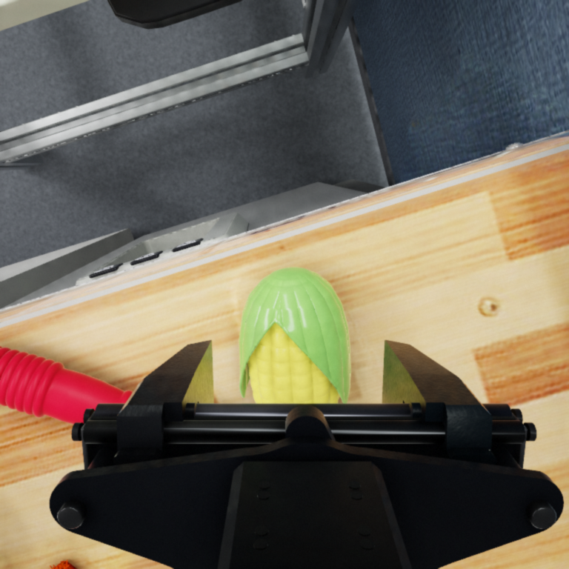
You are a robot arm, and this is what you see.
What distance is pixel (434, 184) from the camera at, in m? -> Approx. 0.207m.
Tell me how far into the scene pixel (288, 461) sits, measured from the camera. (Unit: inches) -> Approx. 4.1in.
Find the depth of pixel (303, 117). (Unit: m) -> Approx. 0.909m.
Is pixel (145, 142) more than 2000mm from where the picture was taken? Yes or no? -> No.
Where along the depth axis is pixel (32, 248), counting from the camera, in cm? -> Approx. 96.1cm.
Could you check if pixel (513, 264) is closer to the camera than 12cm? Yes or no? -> No.
